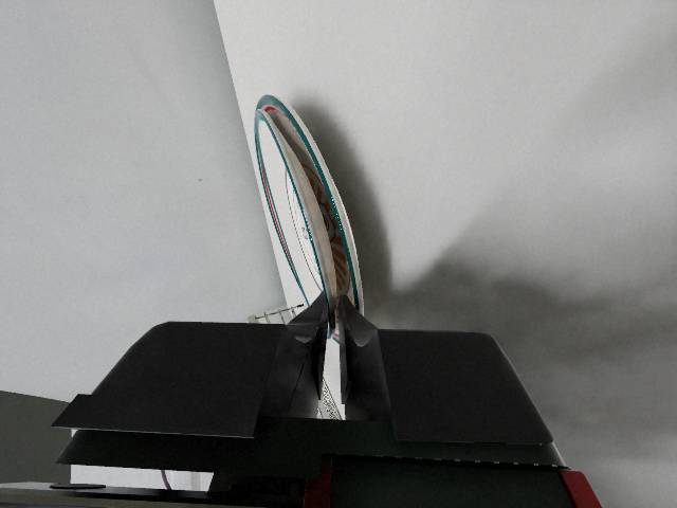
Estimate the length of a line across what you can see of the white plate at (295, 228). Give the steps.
Real span ≈ 12.6 cm
Edge pixels: (267, 113), (335, 330)
Span in pixels = √((335 − 267)² + (330 − 113)²) = 227 px
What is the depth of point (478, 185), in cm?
6.0
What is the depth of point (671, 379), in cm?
4.1
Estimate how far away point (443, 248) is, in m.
0.078
